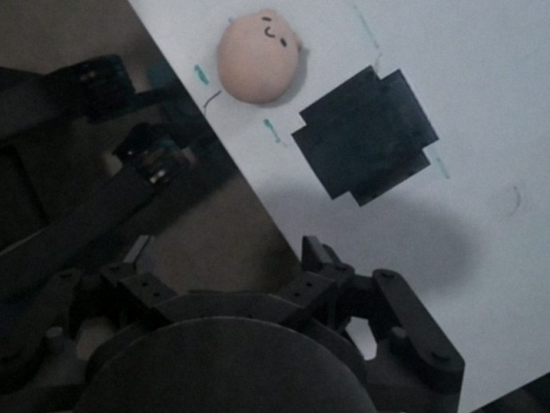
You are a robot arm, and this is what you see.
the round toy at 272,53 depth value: 325 millimetres
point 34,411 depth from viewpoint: 95 millimetres
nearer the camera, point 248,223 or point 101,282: point 101,282
